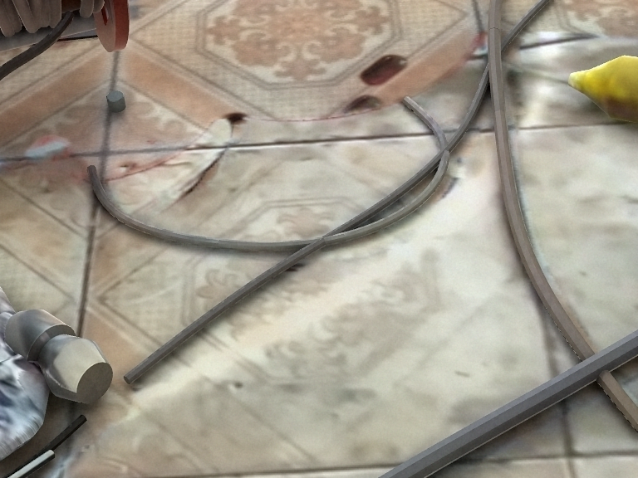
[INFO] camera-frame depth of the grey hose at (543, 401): 772mm
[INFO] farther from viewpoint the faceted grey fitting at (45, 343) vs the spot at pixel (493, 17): The spot at pixel (493, 17)
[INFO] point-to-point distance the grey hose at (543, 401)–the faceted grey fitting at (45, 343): 308mm
